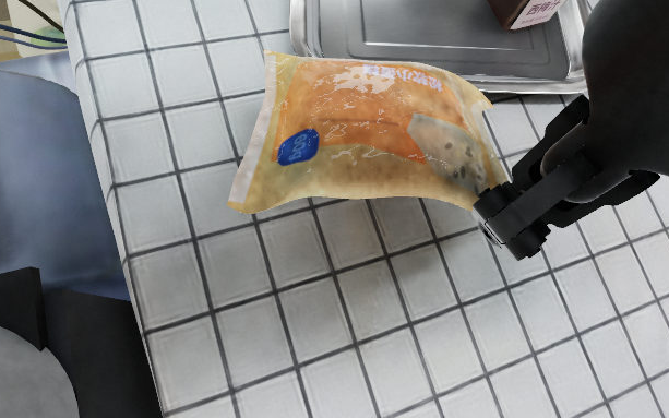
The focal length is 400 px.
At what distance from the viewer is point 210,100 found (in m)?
0.30

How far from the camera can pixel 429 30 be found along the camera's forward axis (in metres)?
0.32

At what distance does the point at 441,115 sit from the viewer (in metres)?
0.22

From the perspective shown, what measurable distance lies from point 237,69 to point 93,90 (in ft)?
0.30

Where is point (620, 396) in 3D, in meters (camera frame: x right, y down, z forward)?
(0.201, 0.132, 0.249)

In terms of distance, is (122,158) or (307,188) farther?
(122,158)

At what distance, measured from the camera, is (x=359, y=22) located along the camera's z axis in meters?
0.32

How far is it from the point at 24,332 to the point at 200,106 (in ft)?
0.54

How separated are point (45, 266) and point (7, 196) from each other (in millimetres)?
76

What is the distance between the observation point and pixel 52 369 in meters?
0.24

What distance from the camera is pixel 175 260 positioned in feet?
0.87

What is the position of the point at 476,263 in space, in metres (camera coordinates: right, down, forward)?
(0.104, 0.039, 0.273)

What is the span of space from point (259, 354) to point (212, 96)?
0.18 metres

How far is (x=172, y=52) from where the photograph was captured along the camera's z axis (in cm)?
30.9

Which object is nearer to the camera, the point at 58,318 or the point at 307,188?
the point at 307,188

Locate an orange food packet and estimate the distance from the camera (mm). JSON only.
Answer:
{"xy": [354, 116], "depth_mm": 213}

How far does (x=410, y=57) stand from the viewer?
31.5 cm

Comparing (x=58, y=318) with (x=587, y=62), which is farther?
(x=58, y=318)
